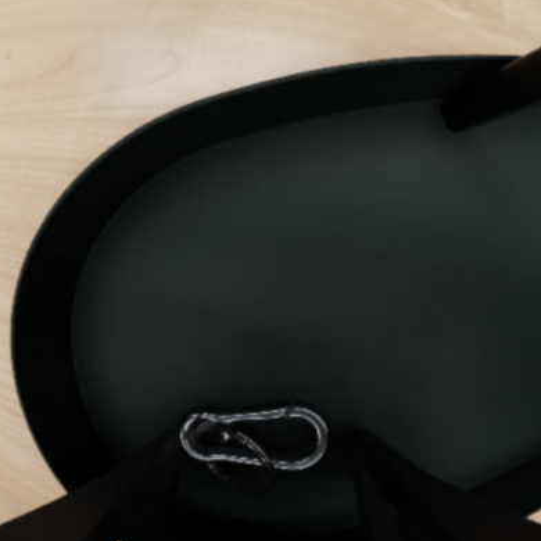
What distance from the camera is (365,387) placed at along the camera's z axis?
0.327 ft

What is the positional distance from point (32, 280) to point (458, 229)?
12.1cm

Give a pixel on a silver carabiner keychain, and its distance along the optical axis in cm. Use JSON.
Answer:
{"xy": [267, 411], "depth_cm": 9.4}

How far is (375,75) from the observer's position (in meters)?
0.065

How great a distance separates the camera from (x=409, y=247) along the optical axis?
94 mm

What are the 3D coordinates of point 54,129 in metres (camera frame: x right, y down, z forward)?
(-0.074, -0.049, 0.093)

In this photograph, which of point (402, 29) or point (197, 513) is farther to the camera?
point (197, 513)

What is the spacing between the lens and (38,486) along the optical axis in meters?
0.114

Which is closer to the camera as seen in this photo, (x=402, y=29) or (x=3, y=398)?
(x=402, y=29)

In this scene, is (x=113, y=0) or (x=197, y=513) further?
(x=197, y=513)

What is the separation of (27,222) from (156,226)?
5.3cm

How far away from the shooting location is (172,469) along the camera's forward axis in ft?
0.288

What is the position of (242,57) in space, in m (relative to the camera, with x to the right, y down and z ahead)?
(-0.008, -0.065, 0.089)

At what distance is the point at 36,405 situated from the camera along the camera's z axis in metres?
0.078

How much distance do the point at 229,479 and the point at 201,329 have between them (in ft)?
0.174

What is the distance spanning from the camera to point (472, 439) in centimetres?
10.2

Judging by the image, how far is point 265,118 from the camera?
81 mm

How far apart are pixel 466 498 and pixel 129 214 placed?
0.112 metres
